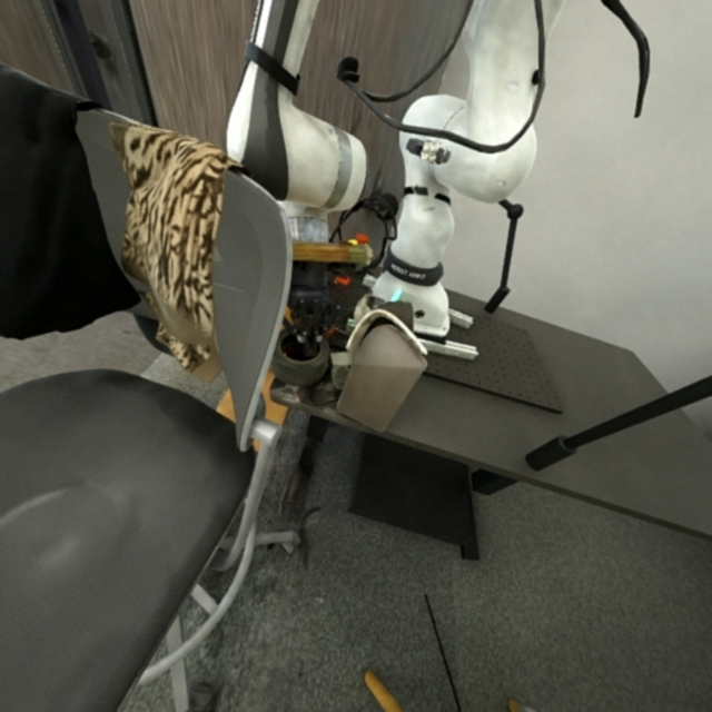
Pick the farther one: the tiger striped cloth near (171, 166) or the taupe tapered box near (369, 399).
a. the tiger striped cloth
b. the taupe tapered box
b
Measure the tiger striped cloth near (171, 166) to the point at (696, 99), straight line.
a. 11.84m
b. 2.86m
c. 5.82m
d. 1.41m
d
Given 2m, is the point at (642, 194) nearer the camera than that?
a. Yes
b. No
a
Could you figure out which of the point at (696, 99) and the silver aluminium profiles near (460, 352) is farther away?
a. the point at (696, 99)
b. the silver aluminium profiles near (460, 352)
a
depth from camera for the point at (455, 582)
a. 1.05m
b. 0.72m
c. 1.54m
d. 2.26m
a
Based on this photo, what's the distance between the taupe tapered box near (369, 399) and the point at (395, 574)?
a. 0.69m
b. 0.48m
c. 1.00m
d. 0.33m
c
